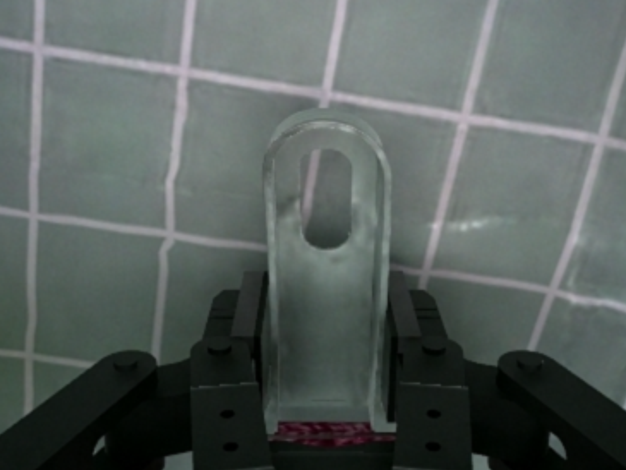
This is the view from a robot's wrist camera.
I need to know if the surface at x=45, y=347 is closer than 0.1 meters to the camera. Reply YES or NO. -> NO
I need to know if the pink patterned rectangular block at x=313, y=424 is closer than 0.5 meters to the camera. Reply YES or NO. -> YES
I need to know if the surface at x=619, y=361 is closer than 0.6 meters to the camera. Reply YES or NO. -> YES
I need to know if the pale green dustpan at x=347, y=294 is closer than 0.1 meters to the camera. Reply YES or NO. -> NO
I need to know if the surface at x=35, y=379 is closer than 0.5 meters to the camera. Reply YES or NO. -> YES
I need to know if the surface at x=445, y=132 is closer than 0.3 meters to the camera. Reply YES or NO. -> YES
